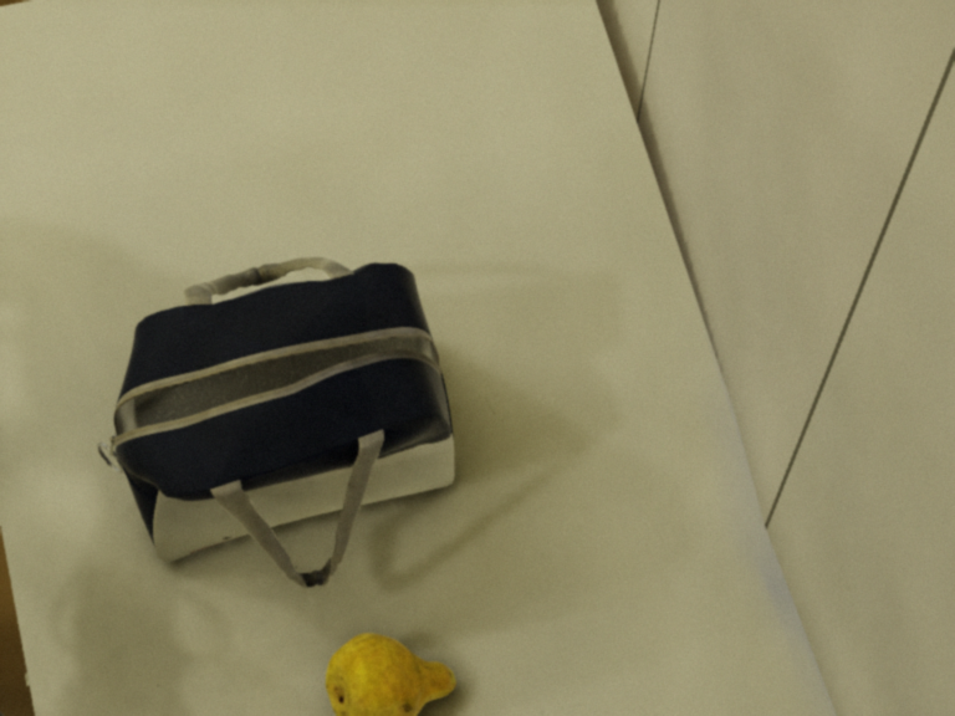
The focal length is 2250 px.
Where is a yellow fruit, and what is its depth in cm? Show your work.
Pixel: (356, 688)
Opposite edges: (325, 674), (453, 674)
Size in the image = 453 - 325 = 128 px
True size ≈ 9.5 cm
Depth = focal length · true size / size in the image = 2250 · 9.5 / 128 = 167.0 cm
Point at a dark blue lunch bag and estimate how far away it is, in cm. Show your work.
Pixel: (256, 389)
Opposite edges: (124, 473), (443, 382)
Size in the image = √((443 - 124)² + (473 - 382)²) = 332 px
True size ≈ 23.6 cm
Depth = focal length · true size / size in the image = 2250 · 23.6 / 332 = 159.9 cm
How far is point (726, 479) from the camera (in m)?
1.752
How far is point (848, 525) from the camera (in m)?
1.522
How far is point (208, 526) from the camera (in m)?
1.672
